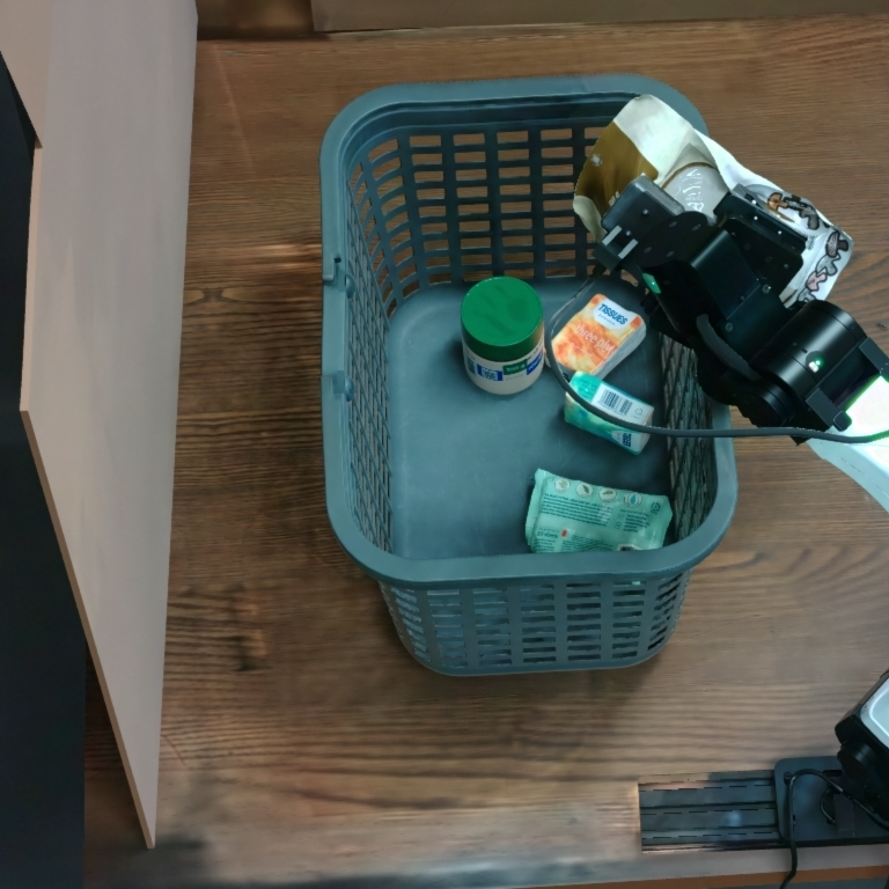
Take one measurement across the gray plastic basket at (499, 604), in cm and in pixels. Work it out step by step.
True size ≈ 46.6 cm
Edge pixels: (510, 78), (541, 672)
Apparent size = √((541 - 510)² + (672 - 78)²) = 595 px
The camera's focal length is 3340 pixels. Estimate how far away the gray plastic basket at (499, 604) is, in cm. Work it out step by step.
Depth = focal length · true size / apparent size = 3340 · 46.6 / 595 = 261.6 cm
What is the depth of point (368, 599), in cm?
272.0
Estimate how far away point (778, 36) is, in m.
2.992
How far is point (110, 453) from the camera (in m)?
2.412
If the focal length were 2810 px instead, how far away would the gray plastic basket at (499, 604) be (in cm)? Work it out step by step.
Depth = focal length · true size / apparent size = 2810 · 46.6 / 595 = 220.1 cm
